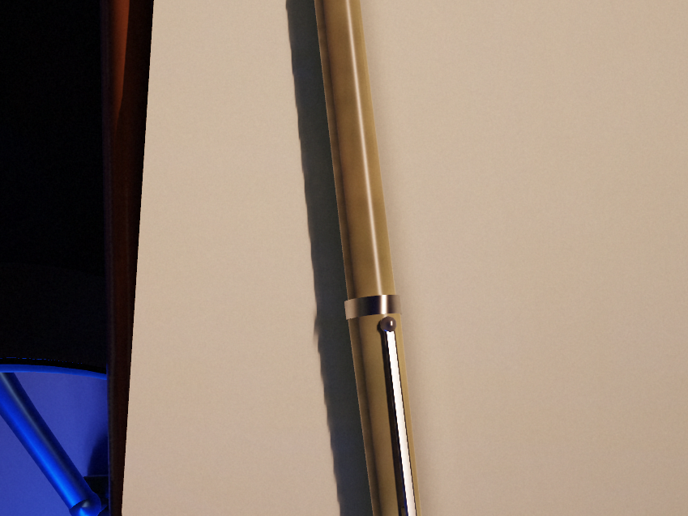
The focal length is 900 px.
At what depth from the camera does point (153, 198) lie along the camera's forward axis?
208 mm

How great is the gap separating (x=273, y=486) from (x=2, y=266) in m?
0.352

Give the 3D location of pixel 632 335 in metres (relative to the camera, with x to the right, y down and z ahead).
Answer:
(0.063, 0.017, 0.203)

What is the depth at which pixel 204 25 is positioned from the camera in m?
0.214

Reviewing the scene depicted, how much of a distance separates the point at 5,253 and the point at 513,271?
1.225 feet

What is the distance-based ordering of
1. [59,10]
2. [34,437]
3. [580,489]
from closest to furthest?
[580,489] → [59,10] → [34,437]

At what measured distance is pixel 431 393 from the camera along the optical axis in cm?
20.1

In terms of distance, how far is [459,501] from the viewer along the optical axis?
19.8cm

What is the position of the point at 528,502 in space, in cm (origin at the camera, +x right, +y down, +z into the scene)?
(4.0, 5.3, 19.7)

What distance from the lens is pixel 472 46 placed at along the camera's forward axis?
0.213 m

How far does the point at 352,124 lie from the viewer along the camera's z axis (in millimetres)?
200

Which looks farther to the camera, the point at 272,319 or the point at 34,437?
the point at 34,437

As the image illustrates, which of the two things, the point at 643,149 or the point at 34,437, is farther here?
the point at 34,437

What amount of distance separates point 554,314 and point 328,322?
5.0cm

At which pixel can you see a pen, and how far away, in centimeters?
(380, 433), 19.0 centimeters

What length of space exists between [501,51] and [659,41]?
0.036 metres

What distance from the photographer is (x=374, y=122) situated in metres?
0.204

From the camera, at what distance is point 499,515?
0.646 ft
